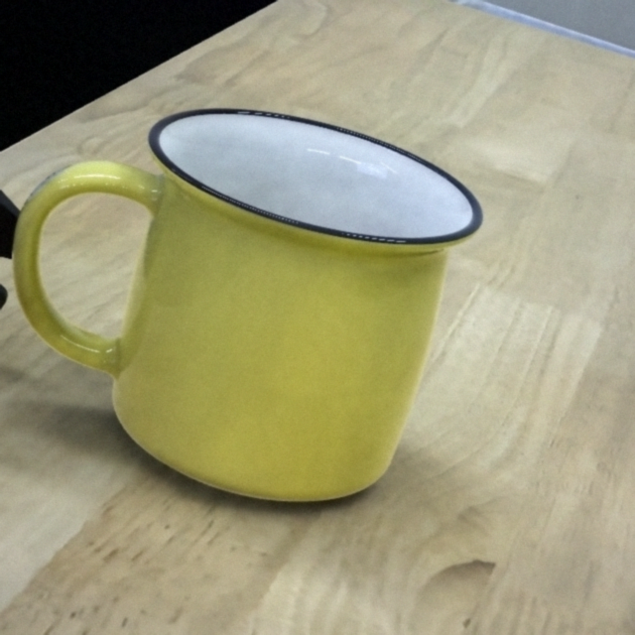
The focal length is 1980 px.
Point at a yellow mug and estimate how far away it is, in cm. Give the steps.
Pixel: (295, 361)
Endpoints: (21, 208), (425, 362)
Size in the image = sqrt((425 - 21)**2 + (362 - 208)**2) = 432 px
Real size ~ 12.0 cm
Distance = focal length * real size / size in the image = 1980 * 12.0 / 432 = 55.0 cm
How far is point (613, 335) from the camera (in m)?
0.744
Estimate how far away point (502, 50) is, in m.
1.126
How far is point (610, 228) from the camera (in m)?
0.866
